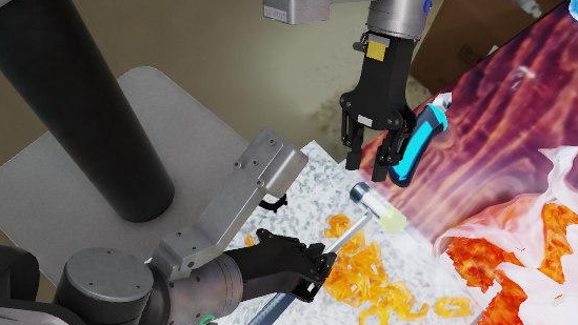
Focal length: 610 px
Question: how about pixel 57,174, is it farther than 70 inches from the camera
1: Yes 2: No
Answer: 2: No

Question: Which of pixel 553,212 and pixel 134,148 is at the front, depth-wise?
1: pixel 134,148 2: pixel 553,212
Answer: 2: pixel 553,212

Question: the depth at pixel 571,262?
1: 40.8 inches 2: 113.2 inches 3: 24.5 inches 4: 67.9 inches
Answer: 3: 24.5 inches

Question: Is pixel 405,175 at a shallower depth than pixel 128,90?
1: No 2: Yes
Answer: 2: Yes

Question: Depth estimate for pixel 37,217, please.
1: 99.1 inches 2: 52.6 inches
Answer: 2: 52.6 inches

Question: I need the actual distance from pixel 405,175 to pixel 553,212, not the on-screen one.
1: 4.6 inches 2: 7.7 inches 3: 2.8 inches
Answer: 2: 7.7 inches

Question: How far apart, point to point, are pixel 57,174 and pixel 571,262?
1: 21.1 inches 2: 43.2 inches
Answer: 2: 43.2 inches

